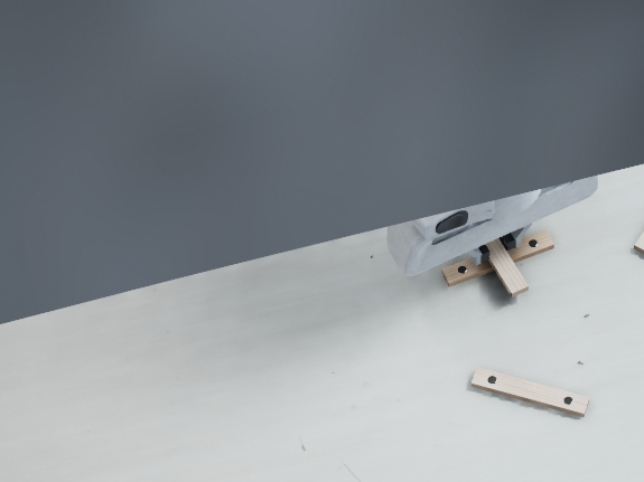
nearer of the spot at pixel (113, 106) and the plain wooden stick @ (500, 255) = spot at pixel (113, 106)
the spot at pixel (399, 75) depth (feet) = 5.3
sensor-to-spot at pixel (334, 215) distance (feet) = 5.6
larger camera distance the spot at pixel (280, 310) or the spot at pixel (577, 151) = spot at pixel (280, 310)
